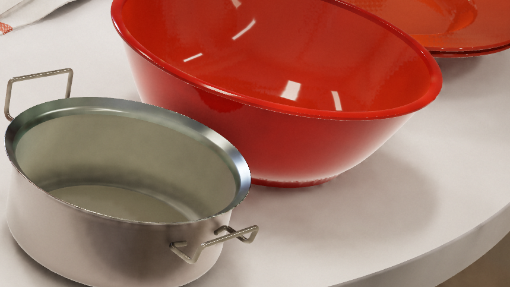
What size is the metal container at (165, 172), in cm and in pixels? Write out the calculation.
Real size ≈ 9.7 cm
Edge pixels: (4, 146), (229, 239)
Apparent size = √((229 - 4)² + (239 - 146)²) = 243 px
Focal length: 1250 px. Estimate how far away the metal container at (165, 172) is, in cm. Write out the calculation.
Depth = focal length × real size / apparent size = 1250 × 9.7 / 243 = 49.9 cm
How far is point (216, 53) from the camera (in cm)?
66.4
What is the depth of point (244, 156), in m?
0.560
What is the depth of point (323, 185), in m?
0.597
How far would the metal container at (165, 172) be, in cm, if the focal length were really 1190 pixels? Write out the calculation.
Depth = focal length × real size / apparent size = 1190 × 9.7 / 243 = 47.5 cm
